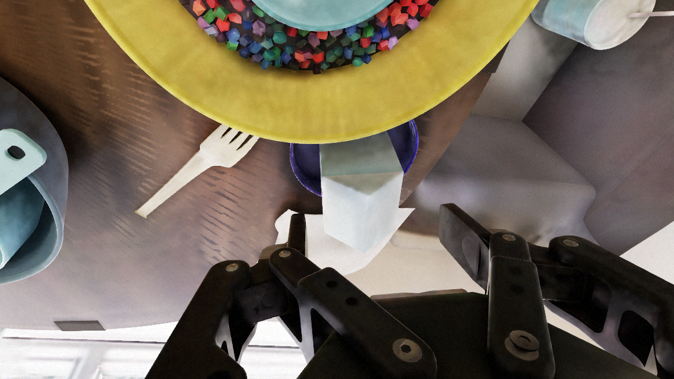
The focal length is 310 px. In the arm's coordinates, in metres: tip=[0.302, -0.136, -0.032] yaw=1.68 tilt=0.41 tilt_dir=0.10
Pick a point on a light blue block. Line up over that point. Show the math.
Light blue block: pixel (363, 197)
Spot straight below the gripper: (367, 209)
Error right in the image: about -0.003 m
Error up in the image: about 0.008 m
Image right, in the arm's axes = (cos(yaw), sin(yaw)) = (cos(1.68), sin(1.68)) = (-0.109, 0.994)
Image up, in the arm's axes = (-sin(yaw), cos(yaw)) = (-0.994, -0.109)
Move = error right * image right + error up * image up = -0.003 * (-0.109, 0.994) + 0.008 * (-0.994, -0.109) = (-0.008, -0.004) m
New position = tip + move = (0.302, -0.136) + (-0.008, -0.004) = (0.294, -0.140) m
Length of the move = sqrt((-0.008)^2 + (-0.004)^2) = 0.009 m
Lined up before moving (within 0.02 m)? 0.009 < 0.02, so yes
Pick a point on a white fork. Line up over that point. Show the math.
White fork: pixel (227, 158)
Spot straight below the gripper: (367, 209)
Error right in the image: about -0.089 m
Error up in the image: about -0.002 m
Image right, in the arm's axes = (cos(yaw), sin(yaw)) = (cos(1.68), sin(1.68)) = (-0.109, 0.994)
Image up, in the arm's axes = (-sin(yaw), cos(yaw)) = (-0.994, -0.109)
Move = error right * image right + error up * image up = -0.089 * (-0.109, 0.994) + (-0.002) * (-0.994, -0.109) = (0.012, -0.088) m
New position = tip + move = (0.302, -0.136) + (0.012, -0.088) = (0.314, -0.224) m
Length of the move = sqrt(0.012^2 + (-0.088)^2) = 0.089 m
Lined up before moving (within 0.02 m)? 0.089 >= 0.02, so no
